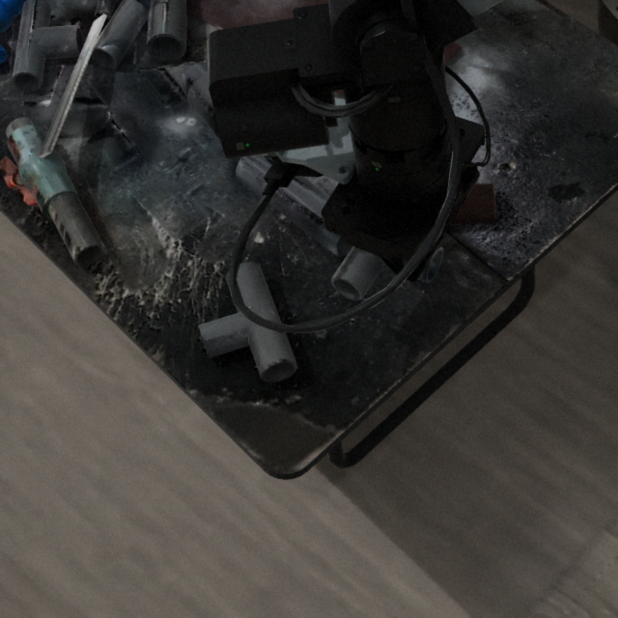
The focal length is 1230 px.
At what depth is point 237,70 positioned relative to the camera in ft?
2.113

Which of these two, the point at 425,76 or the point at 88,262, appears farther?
the point at 88,262

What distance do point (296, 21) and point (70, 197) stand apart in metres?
0.332

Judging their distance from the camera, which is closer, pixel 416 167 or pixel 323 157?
pixel 416 167

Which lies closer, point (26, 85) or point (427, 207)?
point (427, 207)

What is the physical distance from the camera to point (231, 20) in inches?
41.15

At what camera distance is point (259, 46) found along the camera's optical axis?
65.0 cm

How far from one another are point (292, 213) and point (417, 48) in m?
0.330

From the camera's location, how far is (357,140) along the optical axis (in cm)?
69.9

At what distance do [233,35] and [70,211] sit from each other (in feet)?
1.009

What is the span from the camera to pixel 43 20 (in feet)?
3.407

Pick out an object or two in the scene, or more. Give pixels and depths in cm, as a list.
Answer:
- grey pipe tee (284, 362): 84.3 cm
- saw (76, 75): 99.3 cm

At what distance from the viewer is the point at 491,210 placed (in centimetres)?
90.4

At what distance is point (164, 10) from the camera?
1015 millimetres

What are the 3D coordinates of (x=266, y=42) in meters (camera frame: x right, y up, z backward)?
(-0.023, 0.141, -0.651)

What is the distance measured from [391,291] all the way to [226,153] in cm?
12.6

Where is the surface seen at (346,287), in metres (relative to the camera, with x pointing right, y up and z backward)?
(0.025, 0.015, -0.837)

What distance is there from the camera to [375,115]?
0.664m
